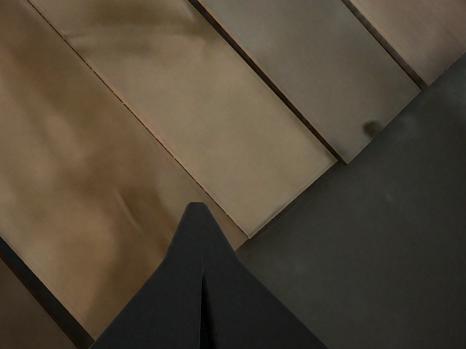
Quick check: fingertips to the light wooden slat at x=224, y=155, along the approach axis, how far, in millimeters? Around 80 millimeters.
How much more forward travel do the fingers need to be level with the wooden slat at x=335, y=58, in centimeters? Around 10.9 centimeters.
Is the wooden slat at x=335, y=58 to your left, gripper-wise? No.
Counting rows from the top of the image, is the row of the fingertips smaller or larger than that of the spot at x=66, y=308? Smaller.
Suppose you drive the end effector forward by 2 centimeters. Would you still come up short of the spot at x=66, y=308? Yes.
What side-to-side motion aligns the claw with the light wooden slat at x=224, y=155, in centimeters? 1.5 centimeters to the right.
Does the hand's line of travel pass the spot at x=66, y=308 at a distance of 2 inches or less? No.
